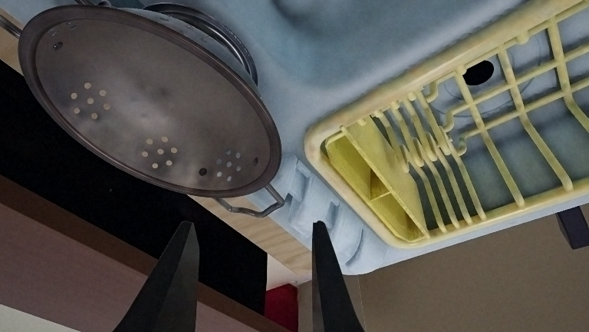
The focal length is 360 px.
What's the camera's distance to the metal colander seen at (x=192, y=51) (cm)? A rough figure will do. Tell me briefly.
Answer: About 10 cm.
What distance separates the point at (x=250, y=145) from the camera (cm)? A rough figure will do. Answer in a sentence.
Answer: I'd say 17 cm.
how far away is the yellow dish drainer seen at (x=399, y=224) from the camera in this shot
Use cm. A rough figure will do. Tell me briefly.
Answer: Around 24 cm.
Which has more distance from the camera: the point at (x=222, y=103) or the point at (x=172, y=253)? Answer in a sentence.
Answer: The farther one is the point at (x=222, y=103).
